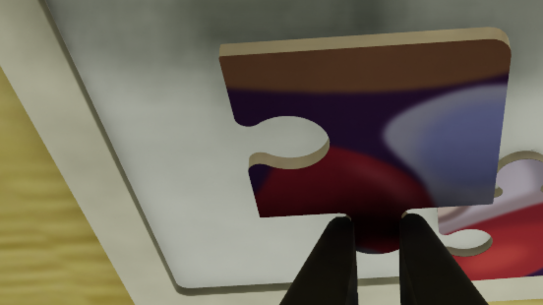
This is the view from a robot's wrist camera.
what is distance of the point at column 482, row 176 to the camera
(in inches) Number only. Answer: 4.1
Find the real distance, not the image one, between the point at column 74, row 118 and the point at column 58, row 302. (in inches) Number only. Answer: 2.8
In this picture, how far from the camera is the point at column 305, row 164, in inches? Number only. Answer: 4.1
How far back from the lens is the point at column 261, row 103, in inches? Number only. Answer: 3.7
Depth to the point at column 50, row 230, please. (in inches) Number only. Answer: 6.8
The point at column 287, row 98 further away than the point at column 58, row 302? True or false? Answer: false
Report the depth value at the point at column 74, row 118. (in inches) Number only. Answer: 5.5
